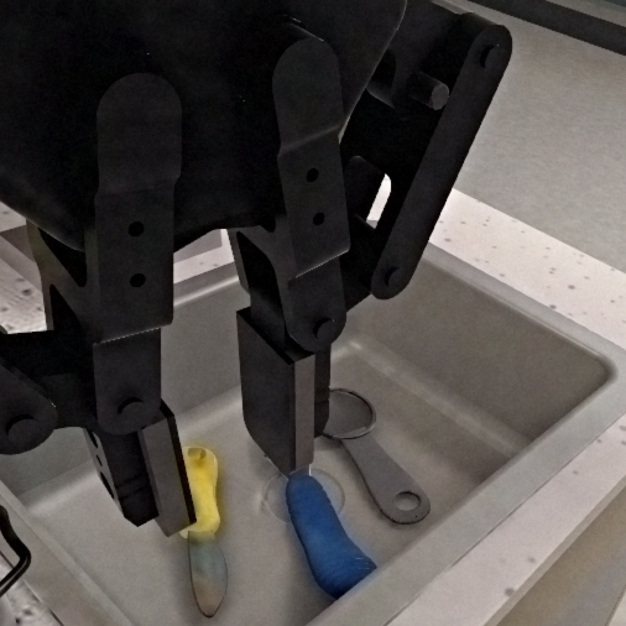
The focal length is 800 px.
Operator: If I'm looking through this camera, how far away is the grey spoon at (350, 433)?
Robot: Approx. 15.5 inches.
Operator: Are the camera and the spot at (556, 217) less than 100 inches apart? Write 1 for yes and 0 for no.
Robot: 1
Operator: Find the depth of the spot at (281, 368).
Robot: Approx. 6.8 inches.
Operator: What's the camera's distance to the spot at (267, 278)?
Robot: Approx. 6.8 inches.
